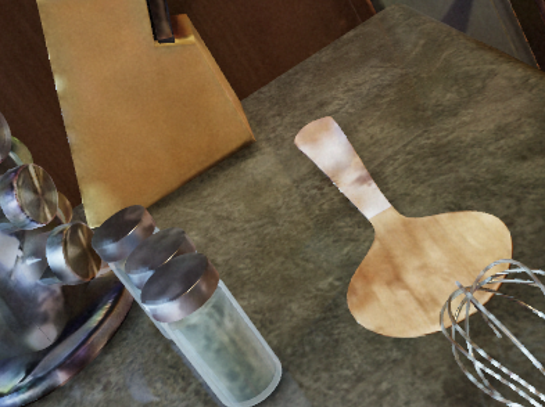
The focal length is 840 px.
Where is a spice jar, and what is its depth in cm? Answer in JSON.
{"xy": [243, 356], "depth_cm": 47.0}
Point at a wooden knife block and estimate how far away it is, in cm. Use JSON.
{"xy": [129, 92], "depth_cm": 73.7}
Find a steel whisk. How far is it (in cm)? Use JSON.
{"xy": [544, 371], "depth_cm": 34.2}
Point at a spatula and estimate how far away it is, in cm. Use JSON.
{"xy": [415, 301], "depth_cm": 47.9}
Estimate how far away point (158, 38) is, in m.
0.725
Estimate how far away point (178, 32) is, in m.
0.756
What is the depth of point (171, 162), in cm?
76.9
